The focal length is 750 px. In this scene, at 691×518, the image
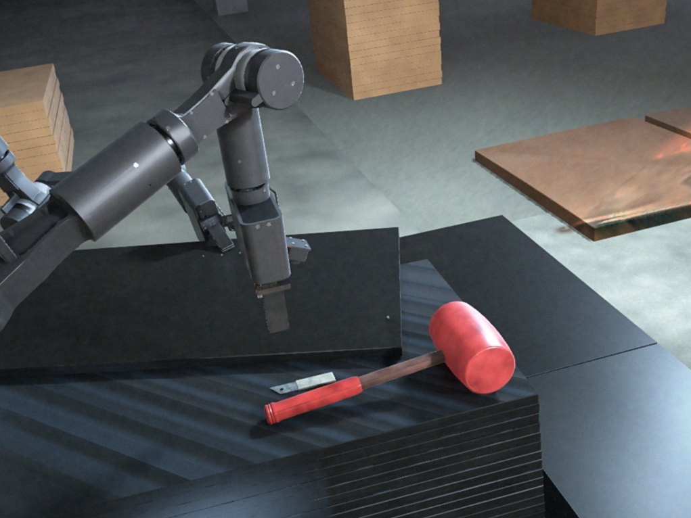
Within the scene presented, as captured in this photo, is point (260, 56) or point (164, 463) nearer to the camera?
point (260, 56)

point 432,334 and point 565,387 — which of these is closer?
point 432,334

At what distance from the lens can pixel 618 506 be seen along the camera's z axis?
112.7cm

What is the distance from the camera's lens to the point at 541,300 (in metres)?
1.664

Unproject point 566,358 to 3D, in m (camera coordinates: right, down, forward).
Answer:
(0.435, 0.195, 1.468)

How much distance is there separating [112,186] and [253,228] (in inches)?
6.65

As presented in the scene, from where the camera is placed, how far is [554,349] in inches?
58.87

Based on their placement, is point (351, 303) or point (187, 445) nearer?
point (187, 445)

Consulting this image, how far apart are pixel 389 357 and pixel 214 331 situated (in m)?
0.261

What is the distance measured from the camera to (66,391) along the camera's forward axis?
1.008 m

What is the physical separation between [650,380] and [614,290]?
58.34 inches

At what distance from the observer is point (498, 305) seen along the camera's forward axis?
1.663 metres

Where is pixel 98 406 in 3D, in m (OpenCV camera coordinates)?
(-0.322, 0.192, 0.972)

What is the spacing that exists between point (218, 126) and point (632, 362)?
1.033 m

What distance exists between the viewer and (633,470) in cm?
118.9

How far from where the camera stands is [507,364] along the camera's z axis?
2.927 feet

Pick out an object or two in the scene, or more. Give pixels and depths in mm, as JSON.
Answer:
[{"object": "utility knife blade", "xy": [300, 384], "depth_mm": 965}, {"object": "red rubber mallet", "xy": [466, 349], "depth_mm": 887}]

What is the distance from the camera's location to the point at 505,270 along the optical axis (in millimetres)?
1802
